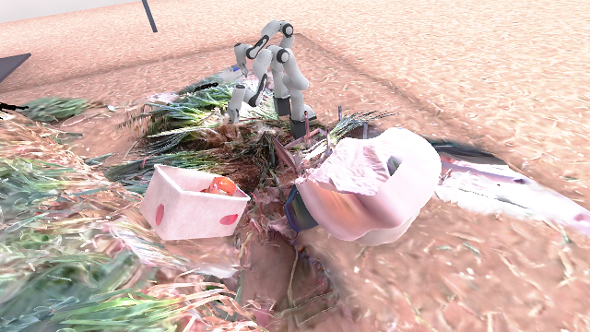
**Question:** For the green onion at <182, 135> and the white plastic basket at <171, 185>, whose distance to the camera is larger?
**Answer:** The green onion.

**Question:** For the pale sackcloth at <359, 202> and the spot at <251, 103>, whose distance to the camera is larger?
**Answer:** The spot at <251, 103>.

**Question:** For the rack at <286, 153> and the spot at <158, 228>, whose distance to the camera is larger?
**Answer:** The rack at <286, 153>.

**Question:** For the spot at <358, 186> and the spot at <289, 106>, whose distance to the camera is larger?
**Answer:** The spot at <289, 106>.

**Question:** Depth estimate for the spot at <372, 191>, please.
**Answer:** 1.61 m.

